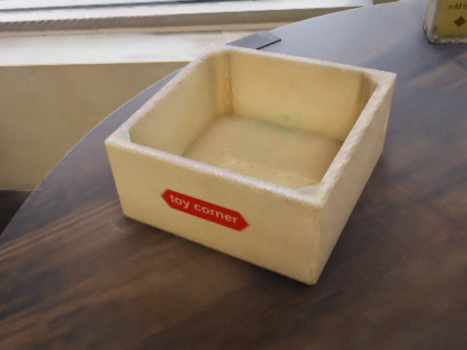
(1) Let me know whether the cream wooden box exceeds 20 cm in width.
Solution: No.
